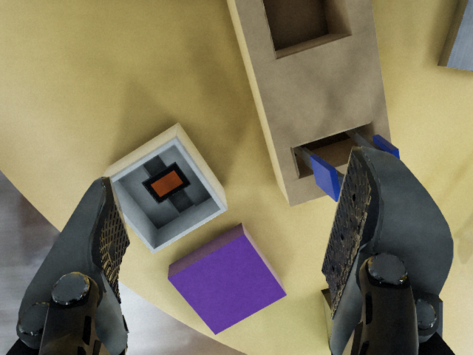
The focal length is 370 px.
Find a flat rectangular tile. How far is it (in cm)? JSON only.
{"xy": [166, 185], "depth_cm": 25.1}
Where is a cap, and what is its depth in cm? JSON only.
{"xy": [228, 272], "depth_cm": 27.4}
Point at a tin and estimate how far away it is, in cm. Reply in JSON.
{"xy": [205, 201], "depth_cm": 25.8}
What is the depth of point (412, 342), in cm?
6.7
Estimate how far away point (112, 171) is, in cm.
23.1
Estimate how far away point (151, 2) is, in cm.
22.1
